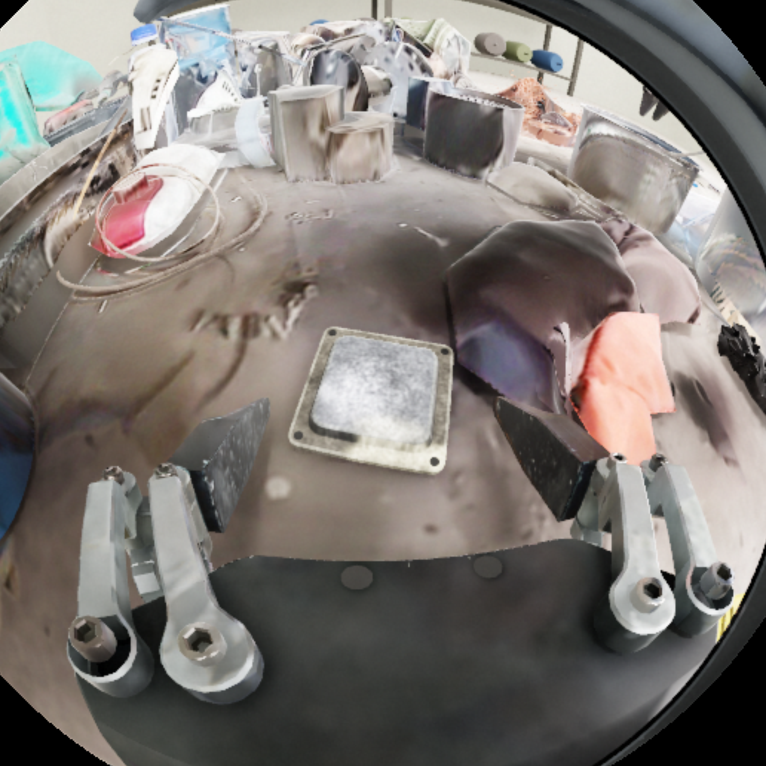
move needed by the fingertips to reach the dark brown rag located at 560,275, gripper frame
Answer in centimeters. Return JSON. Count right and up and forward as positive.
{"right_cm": 10.2, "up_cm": 5.2, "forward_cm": 3.9}
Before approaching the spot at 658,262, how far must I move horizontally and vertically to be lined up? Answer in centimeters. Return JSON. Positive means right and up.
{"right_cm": 20.9, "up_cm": 7.2}
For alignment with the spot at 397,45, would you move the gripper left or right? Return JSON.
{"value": "right"}
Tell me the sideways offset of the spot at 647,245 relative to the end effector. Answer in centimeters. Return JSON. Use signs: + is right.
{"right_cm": 21.7}
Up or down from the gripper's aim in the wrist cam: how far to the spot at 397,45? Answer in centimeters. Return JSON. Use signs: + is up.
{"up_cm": 35.0}
